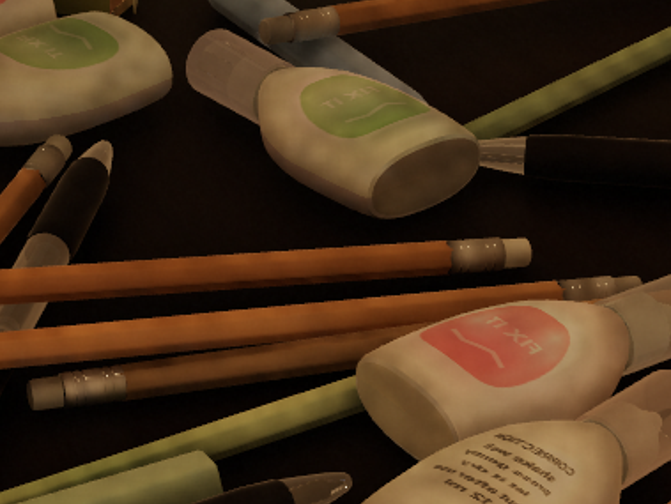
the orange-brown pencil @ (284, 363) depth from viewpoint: 0.647 metres
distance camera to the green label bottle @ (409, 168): 0.705 metres
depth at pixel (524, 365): 0.619 metres
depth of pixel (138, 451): 0.613 metres
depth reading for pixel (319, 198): 0.721 metres
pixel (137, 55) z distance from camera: 0.745 metres
